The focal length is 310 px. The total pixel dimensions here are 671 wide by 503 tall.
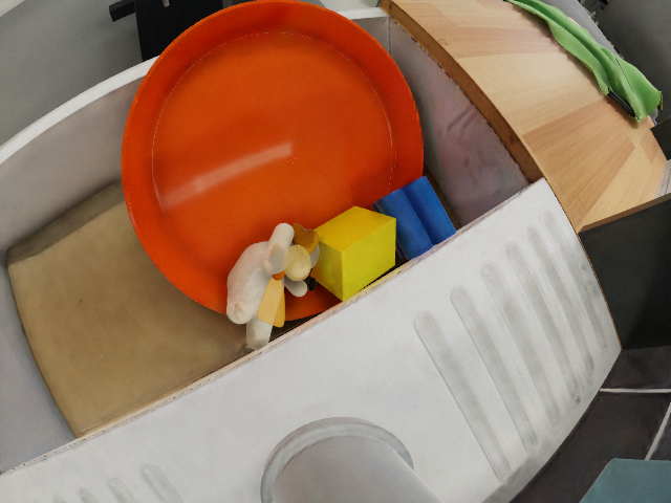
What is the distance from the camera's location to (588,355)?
4.63 inches

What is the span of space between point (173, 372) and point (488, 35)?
12.62 inches

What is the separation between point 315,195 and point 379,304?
103 millimetres

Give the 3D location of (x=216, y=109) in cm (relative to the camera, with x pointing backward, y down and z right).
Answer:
(-14.2, -7.4, -6.2)

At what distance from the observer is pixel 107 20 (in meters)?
0.76

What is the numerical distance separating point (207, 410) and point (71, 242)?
17.3 centimetres

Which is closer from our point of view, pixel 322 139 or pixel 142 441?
pixel 142 441

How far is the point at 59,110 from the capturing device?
107mm

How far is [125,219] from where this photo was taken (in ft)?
0.57

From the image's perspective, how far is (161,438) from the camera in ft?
0.25

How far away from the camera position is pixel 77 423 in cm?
13.2

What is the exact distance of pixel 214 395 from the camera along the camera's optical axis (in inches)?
3.33

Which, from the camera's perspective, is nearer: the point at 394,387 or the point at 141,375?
the point at 394,387

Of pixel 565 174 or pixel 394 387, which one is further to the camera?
pixel 565 174

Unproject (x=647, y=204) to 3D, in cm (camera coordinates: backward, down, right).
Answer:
(-9.1, -2.2, 14.7)

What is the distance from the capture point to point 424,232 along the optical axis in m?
0.18

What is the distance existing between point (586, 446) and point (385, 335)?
0.379 ft
